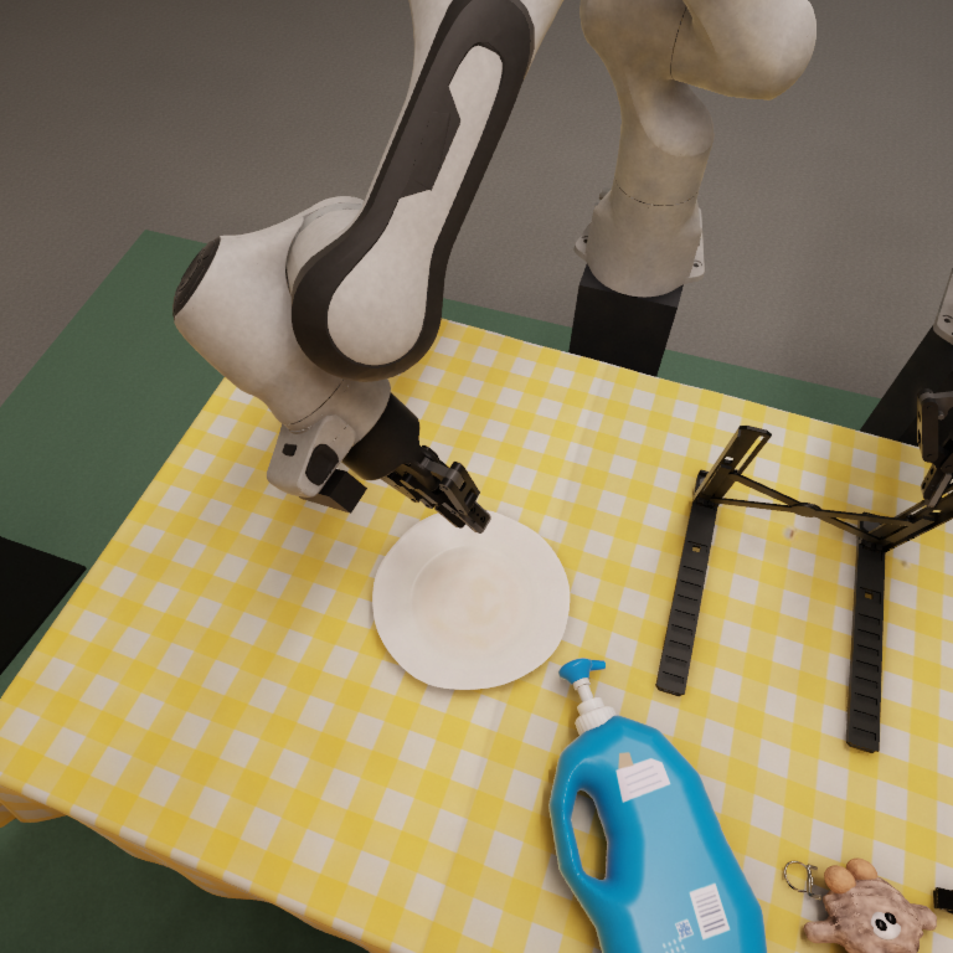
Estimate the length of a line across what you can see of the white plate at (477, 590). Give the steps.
Actual size: about 20.6 cm
Opposite edges: (372, 605), (569, 595)
Size in the image = sqrt((569 - 372)^2 + (605 - 595)^2) = 197 px
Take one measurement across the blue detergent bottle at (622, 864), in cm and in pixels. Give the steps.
Actual size: about 13.8 cm
Opposite edges: (570, 889), (718, 820)
Size in the image = sqrt((718 - 570)^2 + (889 - 820)^2) = 163 px
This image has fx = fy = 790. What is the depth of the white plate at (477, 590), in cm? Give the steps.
Depth = focal length * actual size / size in the image = 790 * 20.6 / 197 = 82.6 cm
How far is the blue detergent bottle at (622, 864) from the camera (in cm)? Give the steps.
Depth = focal length * actual size / size in the image = 790 * 13.8 / 163 = 66.9 cm
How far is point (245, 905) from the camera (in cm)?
131.8
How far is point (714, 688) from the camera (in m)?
0.793
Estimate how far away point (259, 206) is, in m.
2.296
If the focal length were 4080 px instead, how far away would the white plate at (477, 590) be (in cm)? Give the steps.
Depth = focal length * actual size / size in the image = 4080 * 20.6 / 197 = 426.6 cm
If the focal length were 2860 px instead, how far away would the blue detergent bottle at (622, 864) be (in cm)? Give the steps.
Depth = focal length * actual size / size in the image = 2860 * 13.8 / 163 = 242.1 cm
